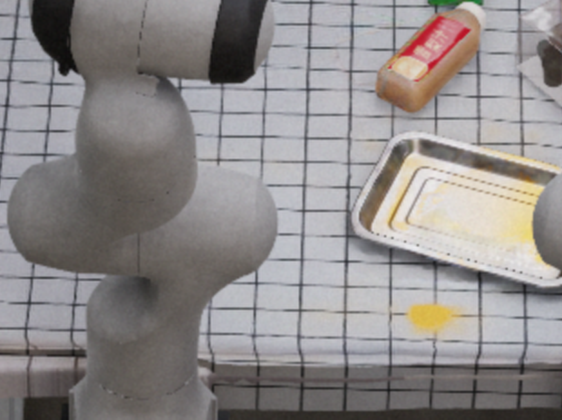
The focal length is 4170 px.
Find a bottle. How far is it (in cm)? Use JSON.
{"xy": [428, 58], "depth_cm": 463.3}
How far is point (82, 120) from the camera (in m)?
3.722
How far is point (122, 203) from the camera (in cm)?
379.0
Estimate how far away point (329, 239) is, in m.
4.469
